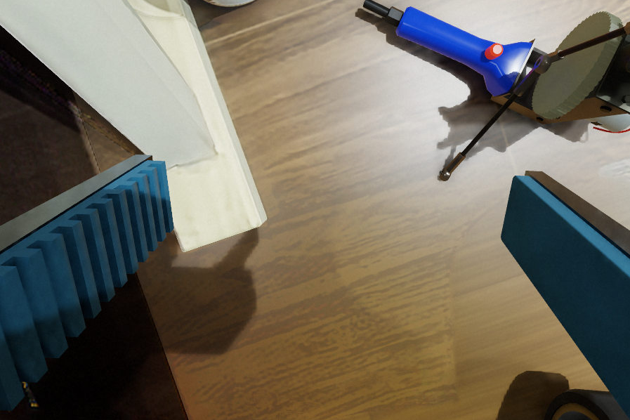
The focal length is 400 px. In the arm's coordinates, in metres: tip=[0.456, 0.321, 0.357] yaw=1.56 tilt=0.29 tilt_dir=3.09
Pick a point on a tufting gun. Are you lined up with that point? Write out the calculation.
Tufting gun: at (580, 74)
Spot straight below the gripper: (340, 160)
Offset right in the image: about 0.174 m
Offset up in the image: about 0.074 m
Image right, in the arm's axes = (cos(yaw), sin(yaw)) = (cos(1.56), sin(1.56)) = (0.011, 1.000)
Image up, in the arm's axes = (-sin(yaw), cos(yaw)) = (-1.000, 0.011)
Move = offset right * image right + offset up * image up = 0.174 * (0.011, 1.000) + 0.074 * (-1.000, 0.011) = (-0.072, 0.175) m
Target = tip + move = (0.456, 0.321) + (-0.072, 0.175) = (0.384, 0.496) m
Distance to move = sqrt((-0.072)^2 + 0.175^2) = 0.189 m
Lined up (within 0.02 m)? 0.189 >= 0.02, so no
